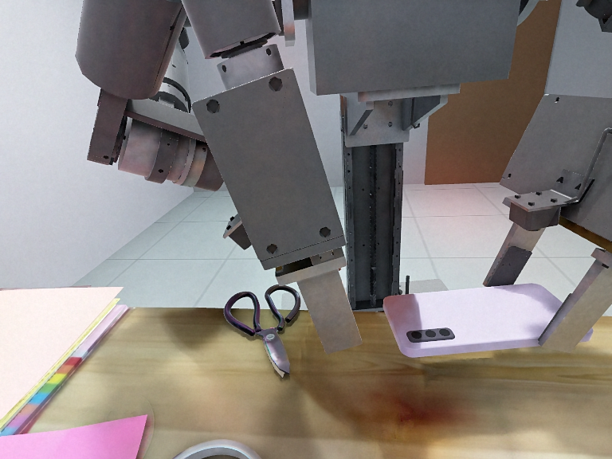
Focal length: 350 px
The pale yellow strip located at x=77, y=341 lies at roughly 38.7 cm from the camera.
Of the purple-black scissors located at x=276, y=347 and the light purple phone located at x=514, y=304, the one farther from the camera is the purple-black scissors.
The point at x=142, y=74 has a depth from the camera of 27.6 cm.
The point at x=152, y=72 is farther from the camera than the point at x=224, y=115 by 14.1 cm.
